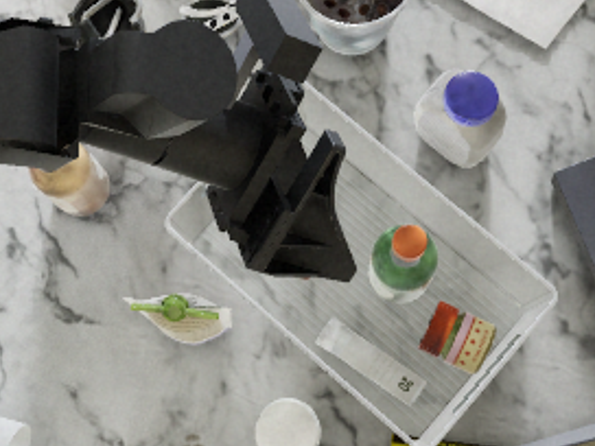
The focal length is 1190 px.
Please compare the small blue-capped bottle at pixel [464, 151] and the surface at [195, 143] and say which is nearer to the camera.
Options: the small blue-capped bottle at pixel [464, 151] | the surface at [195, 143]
the surface at [195, 143]
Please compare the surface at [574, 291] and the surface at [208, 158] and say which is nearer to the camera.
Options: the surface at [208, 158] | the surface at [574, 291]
the surface at [208, 158]
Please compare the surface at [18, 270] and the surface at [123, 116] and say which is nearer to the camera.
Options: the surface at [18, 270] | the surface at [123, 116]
the surface at [123, 116]
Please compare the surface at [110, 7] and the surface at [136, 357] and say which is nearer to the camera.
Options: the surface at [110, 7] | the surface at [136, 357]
the surface at [110, 7]
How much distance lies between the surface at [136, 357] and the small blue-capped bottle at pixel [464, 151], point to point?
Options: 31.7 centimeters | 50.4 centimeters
31.7 centimeters
